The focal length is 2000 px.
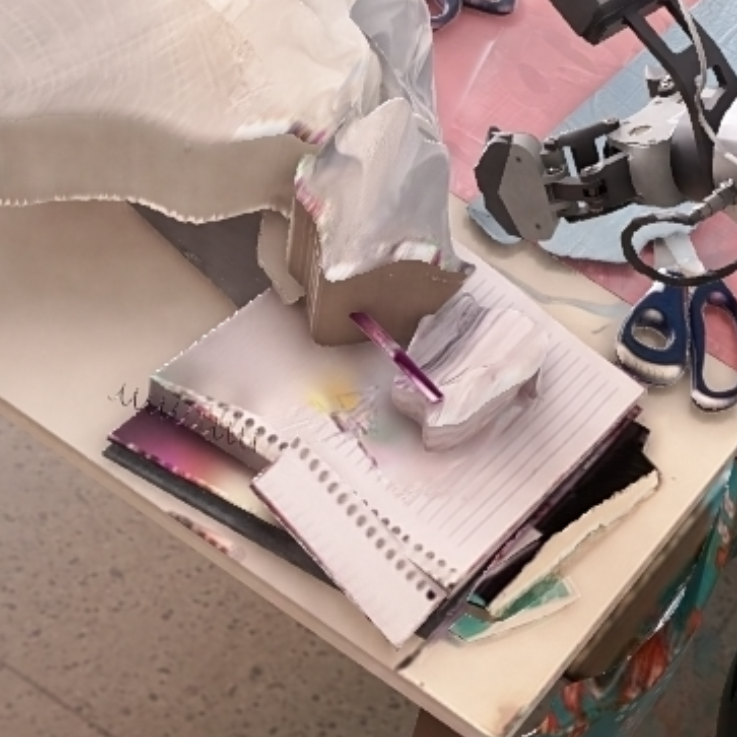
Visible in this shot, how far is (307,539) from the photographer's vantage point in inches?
45.21

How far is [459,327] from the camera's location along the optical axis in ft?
4.052

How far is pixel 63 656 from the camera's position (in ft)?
6.495

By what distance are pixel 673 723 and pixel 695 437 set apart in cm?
80.9

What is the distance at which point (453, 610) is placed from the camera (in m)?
1.171

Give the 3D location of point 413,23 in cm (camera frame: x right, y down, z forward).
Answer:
(2.9, -22.0, 130.2)

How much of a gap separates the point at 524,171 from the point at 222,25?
207 mm

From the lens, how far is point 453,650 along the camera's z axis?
3.802 feet

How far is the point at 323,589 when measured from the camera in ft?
3.852

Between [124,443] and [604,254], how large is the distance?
35.2 cm

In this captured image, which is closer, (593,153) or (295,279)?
(593,153)

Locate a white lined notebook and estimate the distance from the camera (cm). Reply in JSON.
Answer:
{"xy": [285, 449], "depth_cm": 117.4}

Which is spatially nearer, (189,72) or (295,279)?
(189,72)

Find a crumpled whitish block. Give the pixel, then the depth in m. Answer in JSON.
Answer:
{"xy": [443, 348], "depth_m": 1.223}

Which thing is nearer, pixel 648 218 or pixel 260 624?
pixel 648 218

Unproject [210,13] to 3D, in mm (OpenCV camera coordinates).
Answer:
(-90, -202, 1167)

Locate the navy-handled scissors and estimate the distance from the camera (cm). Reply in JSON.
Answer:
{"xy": [648, 366], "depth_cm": 127.8}

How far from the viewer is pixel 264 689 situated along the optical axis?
1.983m

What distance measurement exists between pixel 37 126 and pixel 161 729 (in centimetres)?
94.6

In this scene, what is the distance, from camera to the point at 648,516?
123.1cm
